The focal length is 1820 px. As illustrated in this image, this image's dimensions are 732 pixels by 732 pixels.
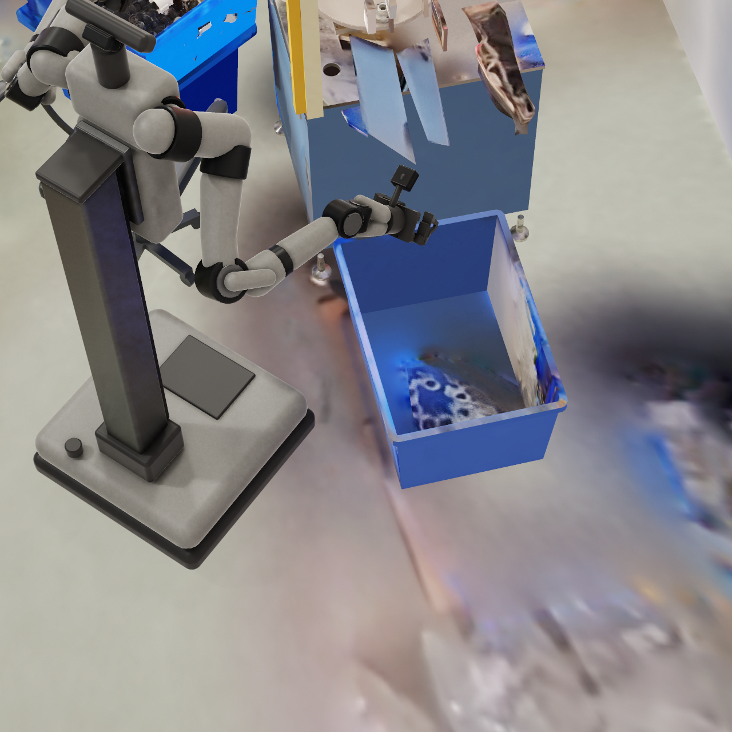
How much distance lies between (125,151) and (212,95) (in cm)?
153.4

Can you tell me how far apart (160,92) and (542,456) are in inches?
60.52

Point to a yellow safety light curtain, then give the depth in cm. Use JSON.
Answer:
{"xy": [308, 83], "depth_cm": 403.3}

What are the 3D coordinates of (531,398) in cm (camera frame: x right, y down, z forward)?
(39.8, 7.9, 438.0)

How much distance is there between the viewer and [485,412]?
4.40m

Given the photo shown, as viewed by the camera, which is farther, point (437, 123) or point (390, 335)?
point (390, 335)

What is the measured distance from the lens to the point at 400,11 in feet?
13.60

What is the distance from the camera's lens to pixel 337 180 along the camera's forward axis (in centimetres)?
440.1

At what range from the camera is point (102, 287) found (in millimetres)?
3516

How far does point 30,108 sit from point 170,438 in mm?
855

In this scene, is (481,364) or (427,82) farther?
(481,364)

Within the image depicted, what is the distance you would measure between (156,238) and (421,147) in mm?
1023

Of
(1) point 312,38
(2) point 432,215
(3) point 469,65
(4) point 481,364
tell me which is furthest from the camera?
(4) point 481,364

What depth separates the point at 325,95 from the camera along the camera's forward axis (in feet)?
13.71

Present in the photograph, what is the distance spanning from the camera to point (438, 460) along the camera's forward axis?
4241 millimetres

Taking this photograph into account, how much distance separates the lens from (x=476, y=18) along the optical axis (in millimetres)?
3963

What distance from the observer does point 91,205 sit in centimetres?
332.2

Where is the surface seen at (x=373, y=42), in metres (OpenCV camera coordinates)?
(0.018, -0.758, 4.263)
